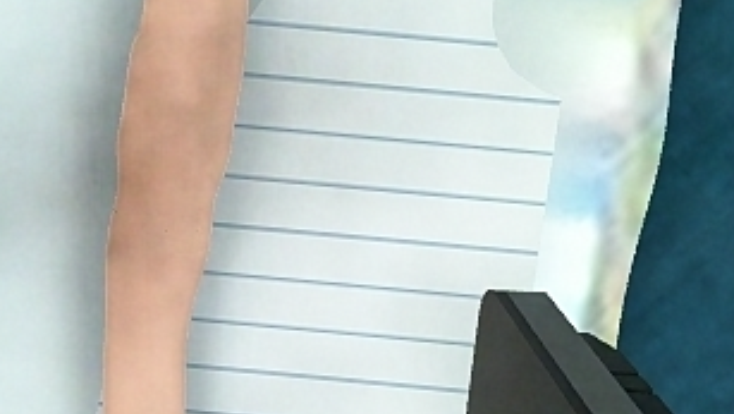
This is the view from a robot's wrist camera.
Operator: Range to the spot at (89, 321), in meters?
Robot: 0.180 m
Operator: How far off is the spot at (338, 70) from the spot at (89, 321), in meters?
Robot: 0.053 m
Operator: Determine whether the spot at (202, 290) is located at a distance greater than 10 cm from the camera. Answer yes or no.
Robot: yes
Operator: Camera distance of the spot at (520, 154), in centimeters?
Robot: 18.3 cm
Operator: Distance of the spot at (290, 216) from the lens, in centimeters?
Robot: 18.0 cm
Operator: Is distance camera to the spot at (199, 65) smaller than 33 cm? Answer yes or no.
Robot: yes
